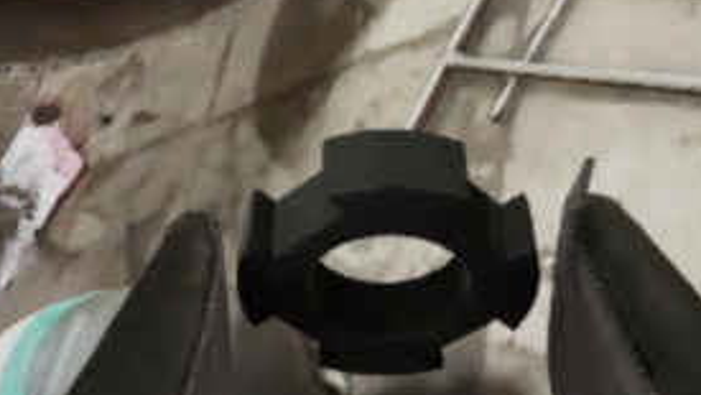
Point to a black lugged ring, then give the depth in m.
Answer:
(373, 202), 0.084 m

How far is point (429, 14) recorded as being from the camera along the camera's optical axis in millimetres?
688

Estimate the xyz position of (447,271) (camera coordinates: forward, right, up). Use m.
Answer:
(0.099, 0.009, -0.007)

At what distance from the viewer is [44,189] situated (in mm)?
979

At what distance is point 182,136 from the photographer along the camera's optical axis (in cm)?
84.4

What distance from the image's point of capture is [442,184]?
8.4cm

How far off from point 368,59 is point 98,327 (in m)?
0.45

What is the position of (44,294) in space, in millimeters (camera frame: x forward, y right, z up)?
(889, -244, -77)

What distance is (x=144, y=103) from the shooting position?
916mm

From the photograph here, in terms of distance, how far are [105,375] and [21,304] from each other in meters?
0.88

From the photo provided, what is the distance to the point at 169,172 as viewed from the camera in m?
0.83

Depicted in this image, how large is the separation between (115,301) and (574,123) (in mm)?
325

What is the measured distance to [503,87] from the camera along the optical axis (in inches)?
23.52

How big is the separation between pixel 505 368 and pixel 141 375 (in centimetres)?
46.5

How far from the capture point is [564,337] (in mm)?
91
